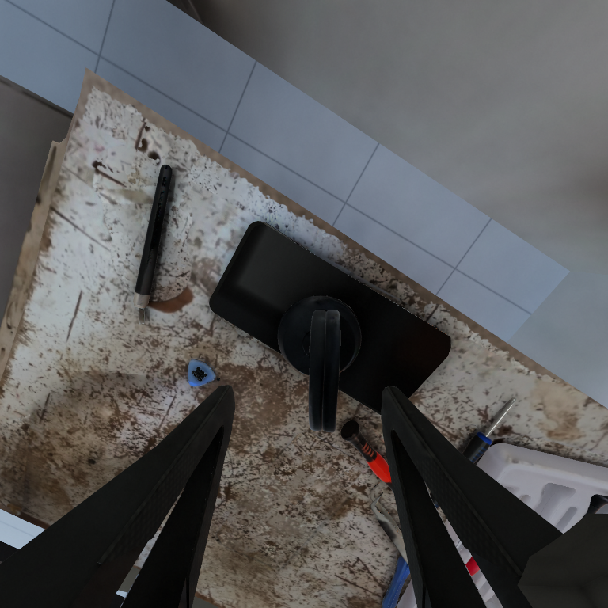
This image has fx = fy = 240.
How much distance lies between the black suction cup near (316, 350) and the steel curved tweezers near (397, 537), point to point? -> Roughly 9.1 in.
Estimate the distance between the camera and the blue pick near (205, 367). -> Roughly 7.3 in.
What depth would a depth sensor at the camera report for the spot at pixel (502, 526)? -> Roughly 1.8 in.
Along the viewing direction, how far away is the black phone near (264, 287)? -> Roughly 6.1 in.
